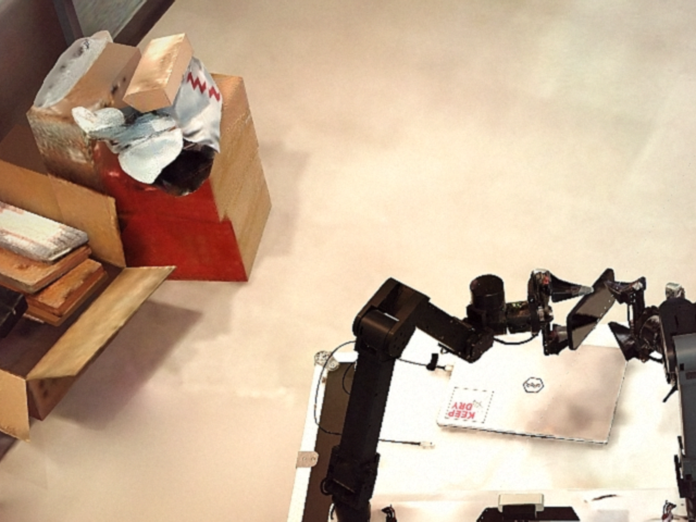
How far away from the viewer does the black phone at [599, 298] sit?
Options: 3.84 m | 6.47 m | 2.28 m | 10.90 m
3.84 m
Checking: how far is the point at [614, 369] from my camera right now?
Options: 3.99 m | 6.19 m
3.99 m
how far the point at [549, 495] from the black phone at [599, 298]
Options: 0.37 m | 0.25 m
0.37 m
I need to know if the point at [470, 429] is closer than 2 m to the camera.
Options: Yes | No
No
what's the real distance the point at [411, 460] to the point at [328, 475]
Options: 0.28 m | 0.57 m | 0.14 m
0.28 m
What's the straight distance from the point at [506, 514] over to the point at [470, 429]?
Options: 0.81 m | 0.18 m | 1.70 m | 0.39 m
0.39 m
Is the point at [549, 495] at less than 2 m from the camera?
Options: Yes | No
No
